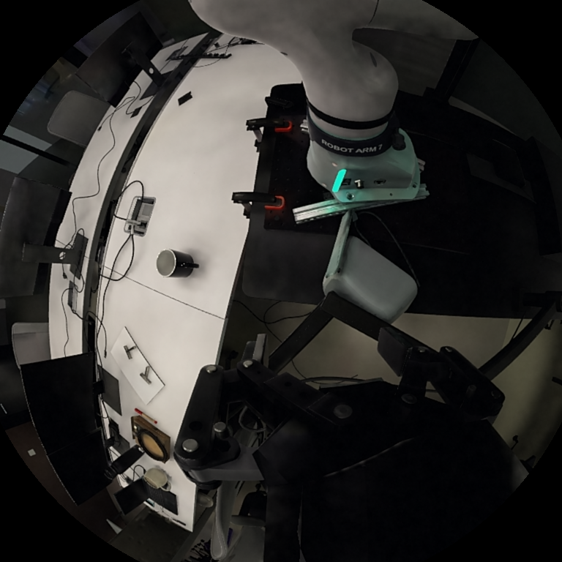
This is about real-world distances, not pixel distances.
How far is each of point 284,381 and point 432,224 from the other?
1.452 feet

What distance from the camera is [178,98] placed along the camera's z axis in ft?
2.36

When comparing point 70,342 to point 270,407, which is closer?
point 270,407

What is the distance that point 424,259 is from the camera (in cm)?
37.2

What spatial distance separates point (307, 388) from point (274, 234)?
0.38m

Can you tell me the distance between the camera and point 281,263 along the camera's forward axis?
0.43 m

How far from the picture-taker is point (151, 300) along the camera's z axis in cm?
68.8

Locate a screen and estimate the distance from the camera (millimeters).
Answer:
(151, 89), 769 millimeters

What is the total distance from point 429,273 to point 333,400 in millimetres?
420

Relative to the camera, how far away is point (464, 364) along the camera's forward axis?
8.1 centimetres

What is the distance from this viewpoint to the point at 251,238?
444 millimetres

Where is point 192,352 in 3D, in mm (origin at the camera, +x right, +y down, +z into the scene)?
(-292, 236, 650)

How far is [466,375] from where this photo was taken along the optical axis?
7.2 cm

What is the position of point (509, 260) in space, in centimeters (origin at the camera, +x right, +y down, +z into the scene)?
(56.5, -5.2, 31.8)

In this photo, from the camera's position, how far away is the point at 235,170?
636 mm

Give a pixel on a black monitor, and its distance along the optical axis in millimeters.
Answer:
[63, 380], 461 millimeters

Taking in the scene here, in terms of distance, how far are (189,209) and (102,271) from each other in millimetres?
551

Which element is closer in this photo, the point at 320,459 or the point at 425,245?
the point at 320,459

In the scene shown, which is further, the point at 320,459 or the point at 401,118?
the point at 401,118

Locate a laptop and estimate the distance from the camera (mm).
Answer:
(167, 496), 680 mm
